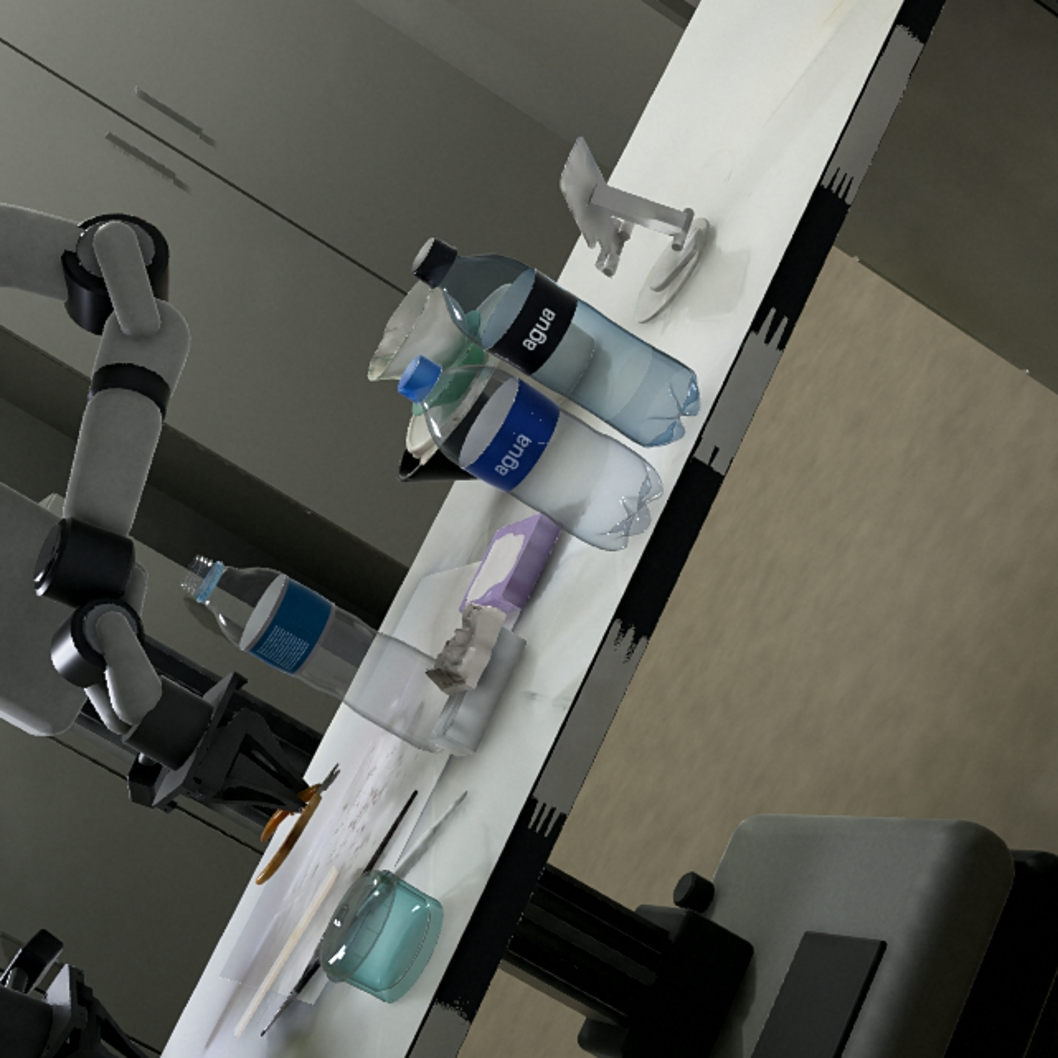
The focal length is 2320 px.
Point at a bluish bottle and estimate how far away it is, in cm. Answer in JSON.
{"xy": [591, 378], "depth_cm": 158.5}
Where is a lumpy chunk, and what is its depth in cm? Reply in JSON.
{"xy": [474, 632], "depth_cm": 165.2}
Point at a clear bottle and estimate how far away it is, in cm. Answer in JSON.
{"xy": [588, 492], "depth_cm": 155.7}
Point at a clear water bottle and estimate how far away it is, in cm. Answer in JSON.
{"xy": [396, 669], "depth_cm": 166.8}
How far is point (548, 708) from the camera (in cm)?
155.5
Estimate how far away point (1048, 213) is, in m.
2.036
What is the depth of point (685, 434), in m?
1.619
